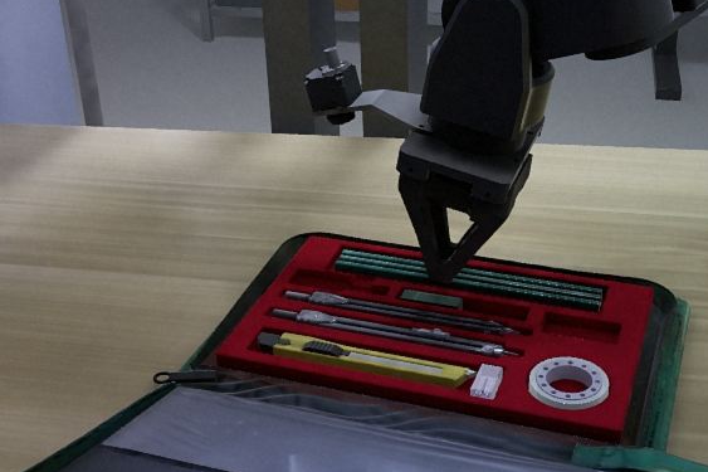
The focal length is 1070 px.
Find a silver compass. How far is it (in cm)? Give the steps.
Pixel: (328, 298)
Endpoints: (285, 292), (520, 333)
Span in pixels = sqrt((520 - 285)**2 + (333 - 292)**2) = 239 px
True span ~ 15.4 cm
Distance from the camera = focal length * true span / span in pixels = 1070 * 15.4 / 239 = 68.9 cm
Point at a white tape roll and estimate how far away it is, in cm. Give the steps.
Pixel: (540, 380)
Endpoints: (529, 383), (608, 383)
Span in pixels = 608 - 529 = 79 px
True span ~ 4.4 cm
Distance from the camera = focal length * true span / span in pixels = 1070 * 4.4 / 79 = 59.6 cm
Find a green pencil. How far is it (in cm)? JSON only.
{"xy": [530, 288], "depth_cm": 69.3}
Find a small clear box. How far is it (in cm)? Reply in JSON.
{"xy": [489, 383], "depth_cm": 60.2}
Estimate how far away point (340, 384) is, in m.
0.61
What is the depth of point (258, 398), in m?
0.61
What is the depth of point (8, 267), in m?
0.76
